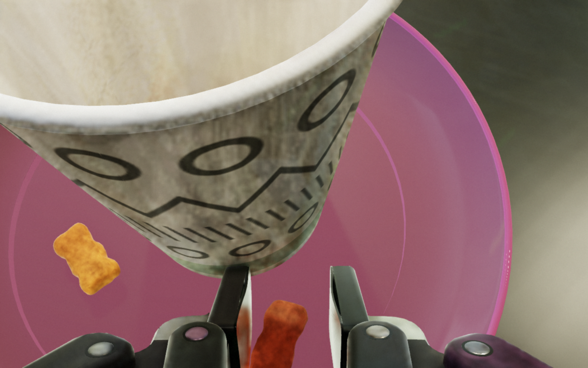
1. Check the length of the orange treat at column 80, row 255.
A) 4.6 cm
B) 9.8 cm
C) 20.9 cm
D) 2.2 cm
D
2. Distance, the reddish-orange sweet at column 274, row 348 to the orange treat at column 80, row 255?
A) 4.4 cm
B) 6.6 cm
B
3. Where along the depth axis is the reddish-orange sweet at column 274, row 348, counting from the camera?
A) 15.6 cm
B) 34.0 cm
A
